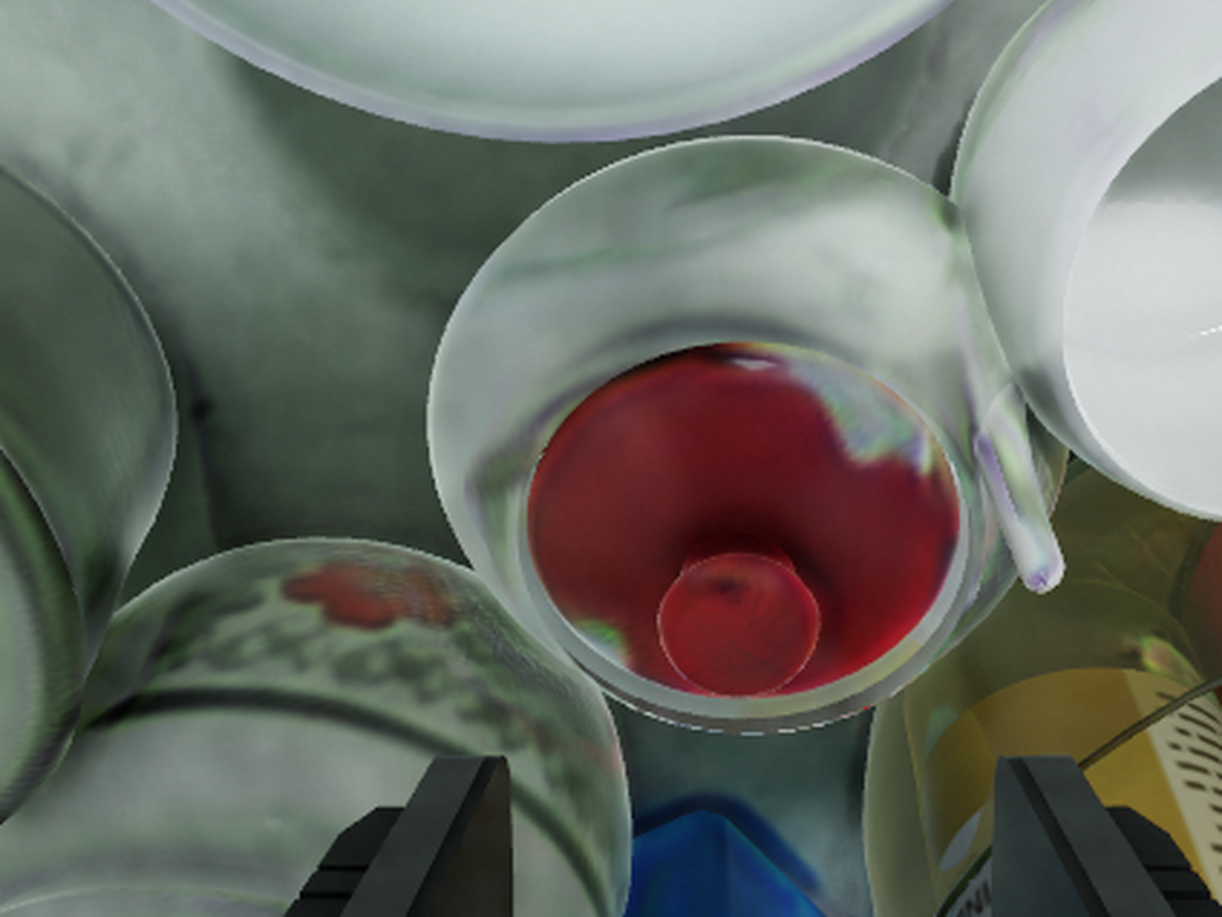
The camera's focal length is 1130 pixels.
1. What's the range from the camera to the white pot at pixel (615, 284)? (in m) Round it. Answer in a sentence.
From the viewpoint of this photo, the white pot at pixel (615, 284) is 0.20 m away.
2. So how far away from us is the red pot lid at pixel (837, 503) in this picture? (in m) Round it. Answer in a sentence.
The range from the camera to the red pot lid at pixel (837, 503) is 0.19 m.
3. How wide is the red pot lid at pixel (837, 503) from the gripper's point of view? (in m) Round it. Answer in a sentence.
For the red pot lid at pixel (837, 503), the width is 0.08 m.
